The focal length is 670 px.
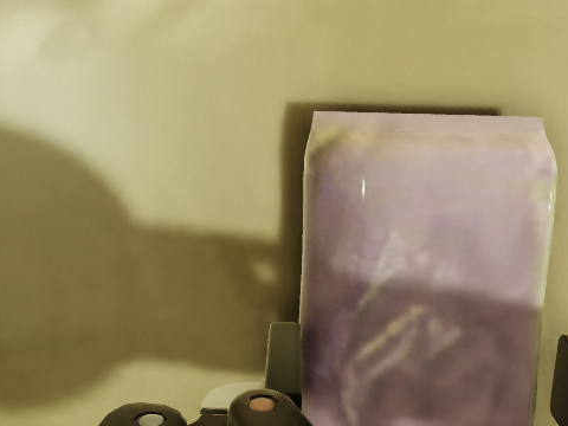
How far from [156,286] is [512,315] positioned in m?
0.087

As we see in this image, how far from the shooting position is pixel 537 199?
0.142 m

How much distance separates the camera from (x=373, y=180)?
143 millimetres

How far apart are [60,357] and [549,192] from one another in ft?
0.422

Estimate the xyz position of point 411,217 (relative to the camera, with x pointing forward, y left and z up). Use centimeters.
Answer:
(14.4, -2.8, -0.1)

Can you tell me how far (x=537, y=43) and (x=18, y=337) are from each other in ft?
0.489

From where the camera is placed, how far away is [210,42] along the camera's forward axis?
0.513 feet

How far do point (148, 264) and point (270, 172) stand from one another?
39 millimetres

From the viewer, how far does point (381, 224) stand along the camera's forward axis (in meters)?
0.145

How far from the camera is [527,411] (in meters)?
0.153

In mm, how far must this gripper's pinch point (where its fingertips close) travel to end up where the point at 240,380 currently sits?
48

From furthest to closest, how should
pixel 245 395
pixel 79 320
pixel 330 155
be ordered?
pixel 79 320 → pixel 330 155 → pixel 245 395

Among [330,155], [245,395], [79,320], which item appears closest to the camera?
[245,395]

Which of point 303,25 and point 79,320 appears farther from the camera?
point 79,320

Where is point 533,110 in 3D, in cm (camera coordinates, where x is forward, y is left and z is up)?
(15.7, -5.9, 2.4)

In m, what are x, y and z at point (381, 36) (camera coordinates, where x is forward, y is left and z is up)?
(0.154, -0.023, 0.041)

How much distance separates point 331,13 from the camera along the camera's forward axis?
6.04 inches

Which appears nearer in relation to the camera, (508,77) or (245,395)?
(245,395)

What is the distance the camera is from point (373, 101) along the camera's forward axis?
15.8 cm

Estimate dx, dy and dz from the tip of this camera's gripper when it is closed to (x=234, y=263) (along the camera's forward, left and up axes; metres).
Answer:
(0.002, 0.048, 0.023)

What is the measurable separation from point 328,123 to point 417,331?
5.1 cm

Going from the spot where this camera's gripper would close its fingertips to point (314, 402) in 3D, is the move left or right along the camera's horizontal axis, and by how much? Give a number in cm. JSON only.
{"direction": "left", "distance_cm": 2.8}

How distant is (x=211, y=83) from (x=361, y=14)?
0.126ft

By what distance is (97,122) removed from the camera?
0.162m

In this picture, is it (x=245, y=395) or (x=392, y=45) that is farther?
(x=392, y=45)

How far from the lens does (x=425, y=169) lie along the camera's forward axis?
142mm
